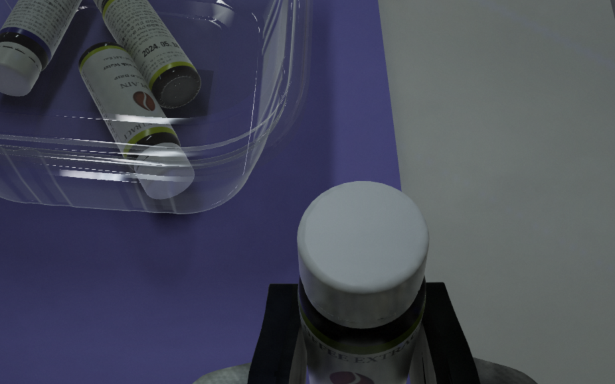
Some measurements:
### does point (x=52, y=341) sit further than 300 millimetres away from the lens
No.

### Not the pixel distance, the real one: how far is point (x=0, y=256) from point (x=52, y=341) (millimetres)? Answer in a sentence.
I'd say 44 millimetres.

### What's the z-distance of point (x=169, y=312) from the camera (millimetres)? Tell me briefly.
Estimated at 246 millimetres.

### Guess how far point (x=550, y=1) is from the lens. [millimetres] Tell me briefly.
Somewhere near 380 millimetres.

### Tell me the distance between the camera and point (x=0, y=256). [millimetres] Tell me briefly.
About 252 millimetres.

### Could you estimate how far point (x=602, y=260) is from the camera (millimetres)? Tell me briefly.
Roughly 279 millimetres.

